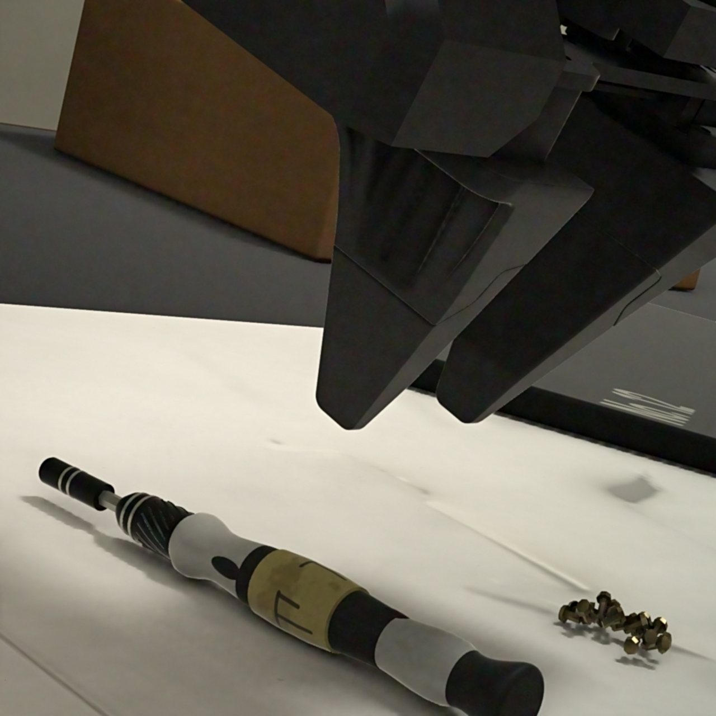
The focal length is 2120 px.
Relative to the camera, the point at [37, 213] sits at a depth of 87.1 cm.
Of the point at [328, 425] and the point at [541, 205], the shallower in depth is the point at [541, 205].
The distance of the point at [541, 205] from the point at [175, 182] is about 63.4 cm.
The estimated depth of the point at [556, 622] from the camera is 50.1 cm.
